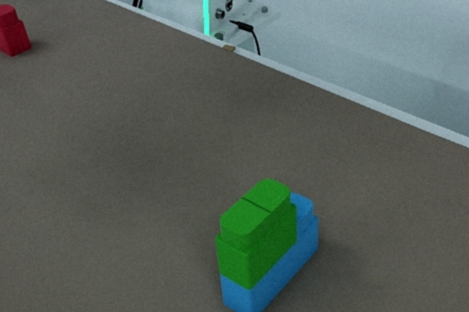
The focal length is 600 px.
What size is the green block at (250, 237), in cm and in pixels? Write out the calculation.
True span ~ 7.7 cm
Endpoints: (219, 271), (290, 196)
Span in the image = sqrt((290 - 219)**2 + (271 - 196)**2) = 103 px
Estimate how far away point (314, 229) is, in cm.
49.2
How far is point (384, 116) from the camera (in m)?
0.659
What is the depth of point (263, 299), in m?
0.461
